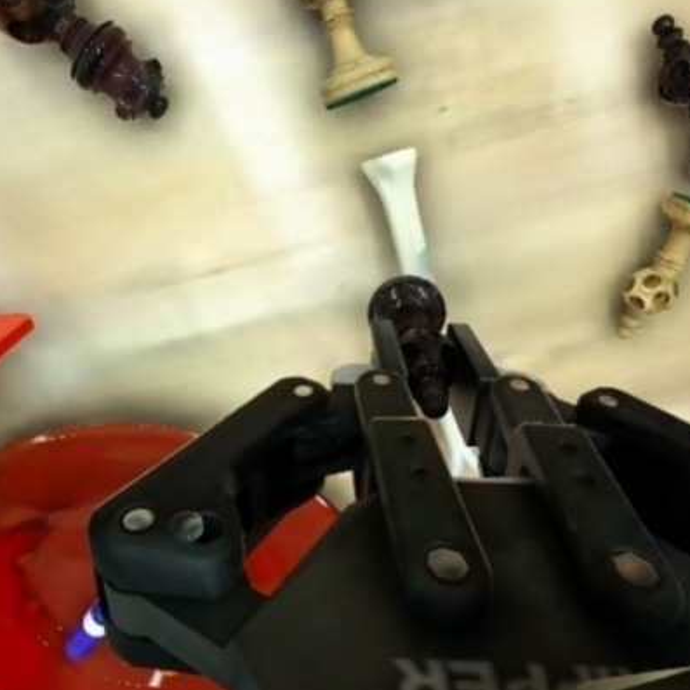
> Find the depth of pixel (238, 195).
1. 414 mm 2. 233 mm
2
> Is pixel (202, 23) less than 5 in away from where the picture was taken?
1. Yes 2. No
2
